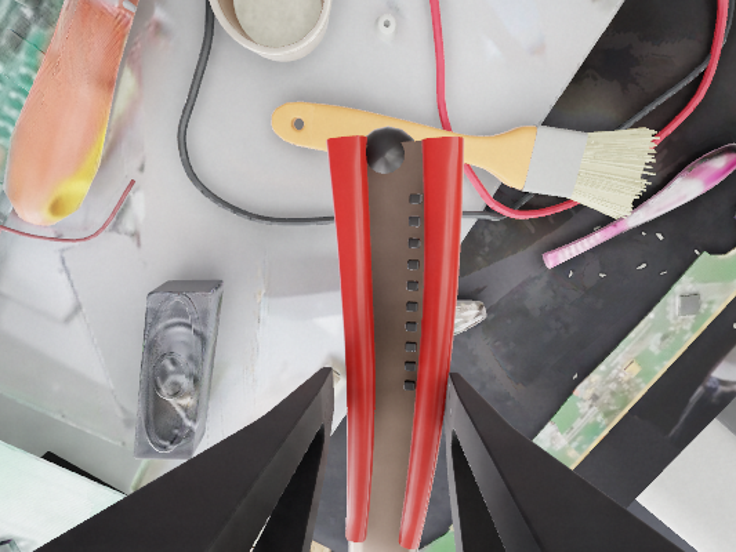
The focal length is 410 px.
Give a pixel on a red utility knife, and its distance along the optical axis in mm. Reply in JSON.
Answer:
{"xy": [401, 296], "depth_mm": 106}

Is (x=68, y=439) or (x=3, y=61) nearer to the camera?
(x=3, y=61)

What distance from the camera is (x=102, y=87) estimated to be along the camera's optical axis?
15.2 cm

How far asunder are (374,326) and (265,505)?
0.05m

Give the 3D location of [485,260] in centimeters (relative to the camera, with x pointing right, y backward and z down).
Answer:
(6.8, -23.3, -0.9)

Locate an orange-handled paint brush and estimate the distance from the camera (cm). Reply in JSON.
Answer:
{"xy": [566, 166], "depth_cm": 18.5}

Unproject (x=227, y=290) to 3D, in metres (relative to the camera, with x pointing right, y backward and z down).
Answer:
(-0.070, -0.210, 0.007)

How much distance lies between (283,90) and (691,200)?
8.80 inches

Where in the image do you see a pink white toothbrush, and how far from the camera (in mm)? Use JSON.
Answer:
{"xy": [703, 180], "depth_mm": 204}

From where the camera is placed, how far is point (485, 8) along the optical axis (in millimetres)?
179

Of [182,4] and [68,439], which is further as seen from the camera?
[68,439]

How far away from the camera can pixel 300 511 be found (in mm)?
90

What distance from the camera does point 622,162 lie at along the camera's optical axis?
18.5cm

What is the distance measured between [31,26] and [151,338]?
128 mm

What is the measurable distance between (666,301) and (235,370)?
245mm

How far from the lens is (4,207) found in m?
0.18

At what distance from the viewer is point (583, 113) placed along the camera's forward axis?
215 millimetres

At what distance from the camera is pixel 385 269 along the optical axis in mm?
106

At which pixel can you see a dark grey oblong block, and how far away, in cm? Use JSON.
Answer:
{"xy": [189, 352], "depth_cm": 19.3}

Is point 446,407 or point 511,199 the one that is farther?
point 511,199

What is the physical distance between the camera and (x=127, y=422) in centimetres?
22.9
